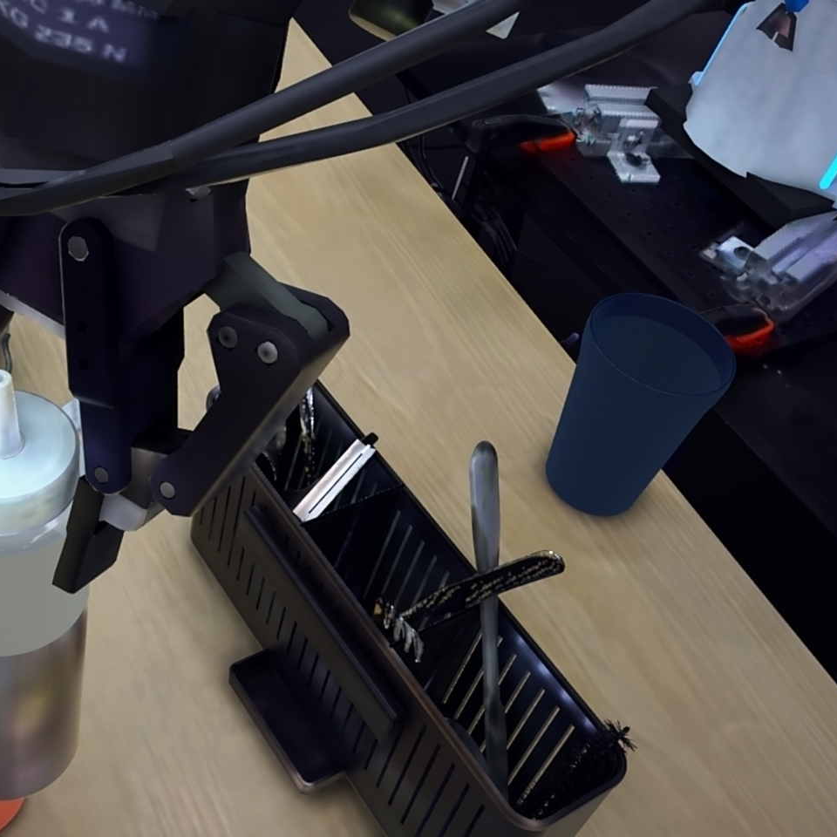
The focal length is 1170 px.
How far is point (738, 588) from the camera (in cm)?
70.0
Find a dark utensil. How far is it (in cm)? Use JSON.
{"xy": [394, 625], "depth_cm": 44.7}
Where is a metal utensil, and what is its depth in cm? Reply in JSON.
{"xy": [492, 728], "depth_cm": 51.9}
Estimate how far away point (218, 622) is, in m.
0.62
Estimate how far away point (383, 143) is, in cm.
17.3
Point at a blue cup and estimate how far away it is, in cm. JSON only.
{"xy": [642, 385], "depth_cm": 62.5}
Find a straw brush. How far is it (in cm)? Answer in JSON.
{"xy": [581, 765], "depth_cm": 48.4}
